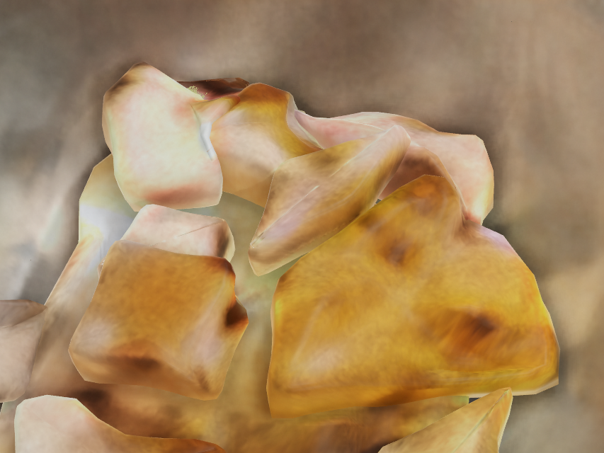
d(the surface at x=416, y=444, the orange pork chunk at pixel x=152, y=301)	78 mm
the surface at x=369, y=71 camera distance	434 mm
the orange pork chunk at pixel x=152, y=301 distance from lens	368 mm
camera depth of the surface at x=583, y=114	394 mm
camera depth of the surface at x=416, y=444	362 mm
